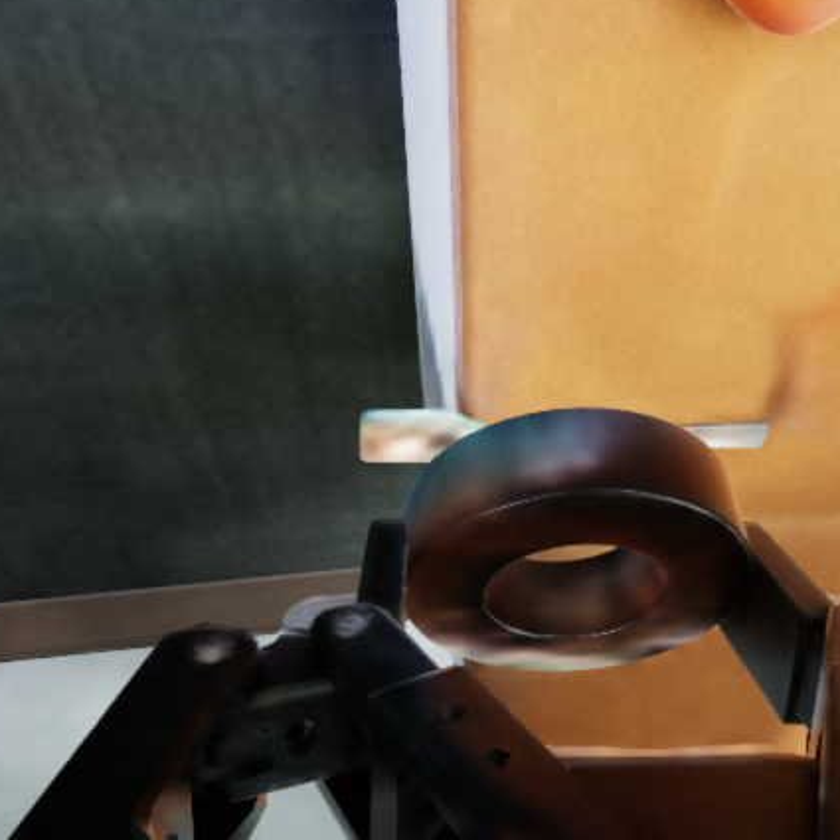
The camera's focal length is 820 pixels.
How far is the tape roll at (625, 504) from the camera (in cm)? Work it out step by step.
Real size ≈ 5.9 cm
Opposite edges: (407, 543), (746, 535)
Apparent size = √((746 - 407)² + (543 - 535)²) = 339 px
Distance = focal length · real size / apparent size = 820 · 5.9 / 339 = 14.3 cm
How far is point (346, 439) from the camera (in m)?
1.03
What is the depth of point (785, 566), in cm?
14.6
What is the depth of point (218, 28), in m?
0.70
